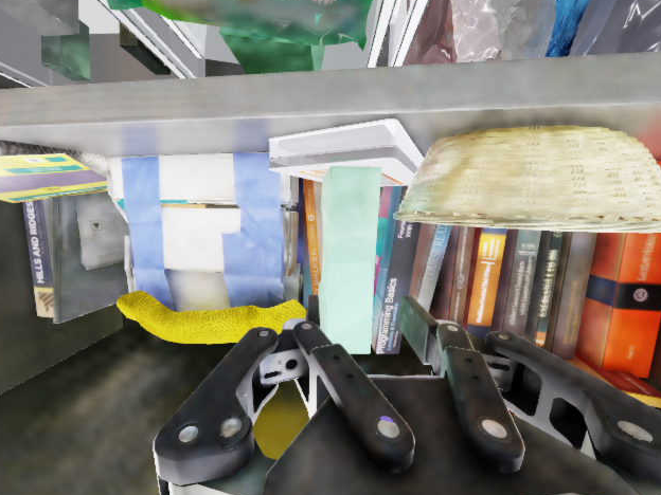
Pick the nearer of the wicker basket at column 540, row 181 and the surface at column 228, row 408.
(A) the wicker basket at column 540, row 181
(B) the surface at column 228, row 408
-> B
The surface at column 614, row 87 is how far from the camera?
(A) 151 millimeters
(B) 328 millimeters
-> A
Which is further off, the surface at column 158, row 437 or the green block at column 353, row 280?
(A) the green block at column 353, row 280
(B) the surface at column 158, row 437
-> A
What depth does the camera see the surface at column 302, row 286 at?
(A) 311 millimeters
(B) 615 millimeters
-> A
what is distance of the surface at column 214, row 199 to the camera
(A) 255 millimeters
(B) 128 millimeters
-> A
